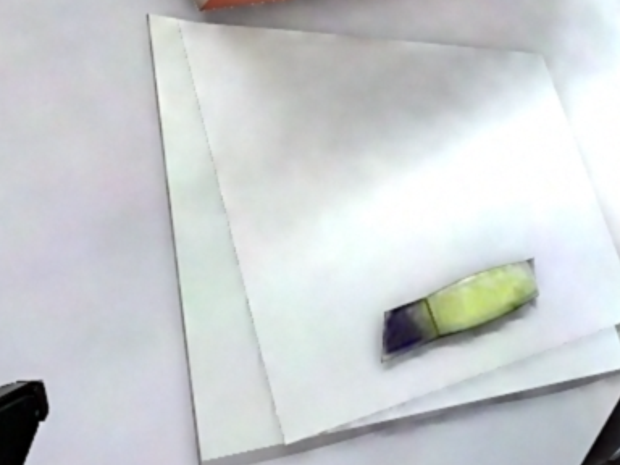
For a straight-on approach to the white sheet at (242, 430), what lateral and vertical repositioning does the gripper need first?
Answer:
left: 47 millimeters, down: 112 millimeters
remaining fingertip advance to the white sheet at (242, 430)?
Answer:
123 millimeters
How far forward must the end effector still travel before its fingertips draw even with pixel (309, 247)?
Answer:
187 millimeters
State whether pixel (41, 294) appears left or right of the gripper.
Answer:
left
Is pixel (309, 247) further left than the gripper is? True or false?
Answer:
true
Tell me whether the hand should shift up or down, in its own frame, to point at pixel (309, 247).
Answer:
down
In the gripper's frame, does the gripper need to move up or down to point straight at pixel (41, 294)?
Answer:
down
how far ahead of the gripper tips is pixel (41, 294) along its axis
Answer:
122 millimeters
